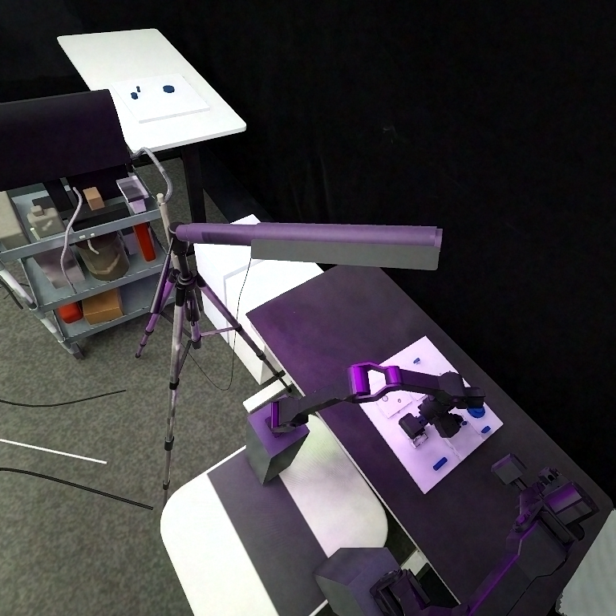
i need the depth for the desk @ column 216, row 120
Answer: The camera is 1.89 m from the desk @ column 216, row 120.
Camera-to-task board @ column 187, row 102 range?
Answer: The task board @ column 187, row 102 sits about 1.91 m away.
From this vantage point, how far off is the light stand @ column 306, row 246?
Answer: Estimated at 0.67 m.
